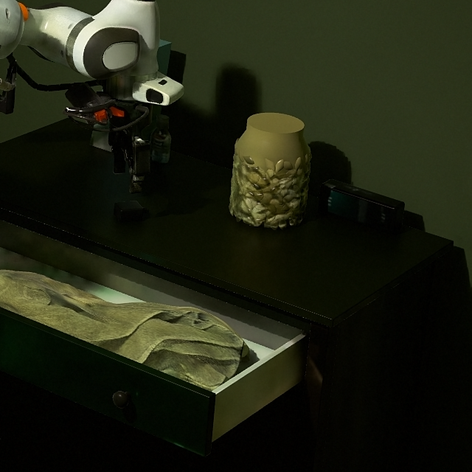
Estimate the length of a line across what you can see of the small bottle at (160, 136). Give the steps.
Physical size ≈ 9.3 cm
Edges: (160, 114), (160, 162)
Size in the image = 162 - 114 = 48 px
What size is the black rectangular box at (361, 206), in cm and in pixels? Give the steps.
Physical size ≈ 16.2 cm
Edges: (319, 193), (402, 219)
Size in the image = √((402 - 319)² + (219 - 193)²) = 87 px
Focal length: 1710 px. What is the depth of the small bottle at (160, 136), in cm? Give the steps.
Depth = focal length × physical size / size in the image = 1710 × 9.3 / 48 = 331.3 cm
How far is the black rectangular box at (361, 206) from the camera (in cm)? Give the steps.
Depth = focal length × physical size / size in the image = 1710 × 16.2 / 87 = 318.4 cm
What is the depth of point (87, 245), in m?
2.98
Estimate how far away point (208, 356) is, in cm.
273.8
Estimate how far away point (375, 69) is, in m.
3.06
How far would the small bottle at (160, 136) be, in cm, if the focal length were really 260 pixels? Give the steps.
Depth = focal length × physical size / size in the image = 260 × 9.3 / 48 = 50.4 cm
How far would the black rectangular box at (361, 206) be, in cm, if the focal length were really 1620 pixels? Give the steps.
Depth = focal length × physical size / size in the image = 1620 × 16.2 / 87 = 301.7 cm
